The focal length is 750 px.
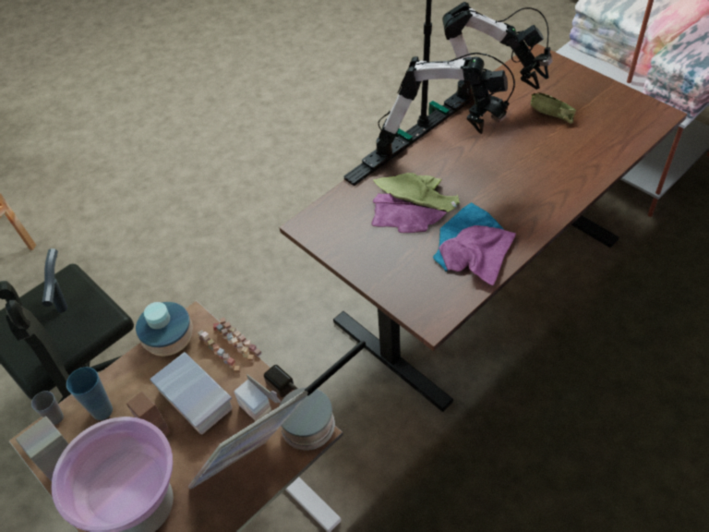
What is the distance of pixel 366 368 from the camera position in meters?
3.33

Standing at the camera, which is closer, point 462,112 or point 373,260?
point 373,260

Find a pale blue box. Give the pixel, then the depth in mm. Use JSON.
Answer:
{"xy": [189, 387], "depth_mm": 2372}

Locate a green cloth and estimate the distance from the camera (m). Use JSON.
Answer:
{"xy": [557, 111], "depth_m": 3.170}

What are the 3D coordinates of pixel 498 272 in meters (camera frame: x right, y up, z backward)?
(0.510, -0.025, -2.651)

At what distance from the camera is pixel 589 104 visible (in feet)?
10.60

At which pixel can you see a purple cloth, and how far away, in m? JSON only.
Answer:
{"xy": [495, 243], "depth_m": 2.743}

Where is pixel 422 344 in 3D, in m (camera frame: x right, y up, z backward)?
(0.308, -0.358, -3.383)

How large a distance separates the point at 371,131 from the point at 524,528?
2.38 metres

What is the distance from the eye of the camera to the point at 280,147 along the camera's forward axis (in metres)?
4.29

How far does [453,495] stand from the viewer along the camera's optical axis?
2.93 meters

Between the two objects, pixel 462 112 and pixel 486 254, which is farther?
pixel 462 112

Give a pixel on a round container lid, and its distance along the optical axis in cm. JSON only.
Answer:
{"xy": [179, 324], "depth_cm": 251.7}

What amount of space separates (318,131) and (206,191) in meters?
0.76

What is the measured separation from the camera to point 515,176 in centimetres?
298.1

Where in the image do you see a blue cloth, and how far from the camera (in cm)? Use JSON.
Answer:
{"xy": [471, 217], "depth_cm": 284.8}

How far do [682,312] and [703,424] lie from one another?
1.846 ft

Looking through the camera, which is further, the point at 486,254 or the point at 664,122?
the point at 664,122

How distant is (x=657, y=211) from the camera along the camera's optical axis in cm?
380.4

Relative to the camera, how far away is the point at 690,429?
119.84 inches

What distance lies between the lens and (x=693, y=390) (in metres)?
3.16

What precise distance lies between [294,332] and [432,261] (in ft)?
3.23
